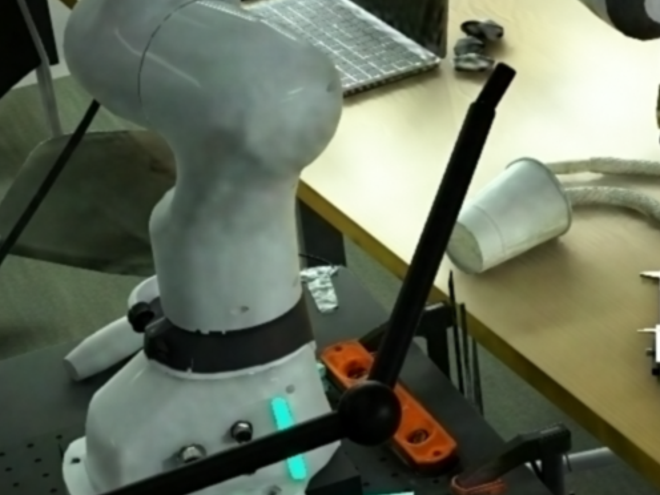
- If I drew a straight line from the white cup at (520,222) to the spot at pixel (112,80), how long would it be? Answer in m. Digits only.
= 0.61
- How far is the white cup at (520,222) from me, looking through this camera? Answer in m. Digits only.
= 2.08
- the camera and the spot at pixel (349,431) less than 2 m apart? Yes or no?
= yes
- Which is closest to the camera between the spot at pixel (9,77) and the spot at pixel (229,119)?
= spot at pixel (229,119)
